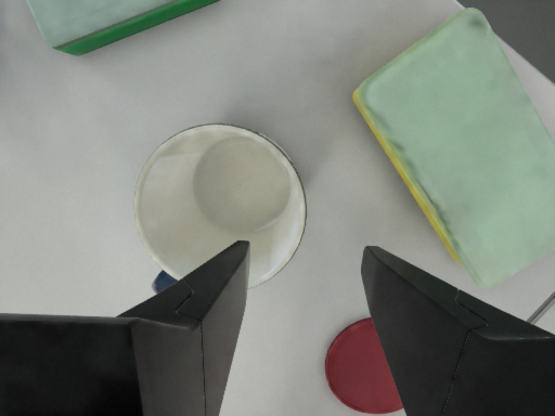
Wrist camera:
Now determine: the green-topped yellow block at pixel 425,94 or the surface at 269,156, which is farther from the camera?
the surface at 269,156
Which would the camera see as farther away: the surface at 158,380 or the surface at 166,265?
the surface at 166,265
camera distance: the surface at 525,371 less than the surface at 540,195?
yes
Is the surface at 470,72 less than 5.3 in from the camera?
no
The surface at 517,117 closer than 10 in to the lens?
yes
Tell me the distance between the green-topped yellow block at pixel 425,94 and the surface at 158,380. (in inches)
7.9 in
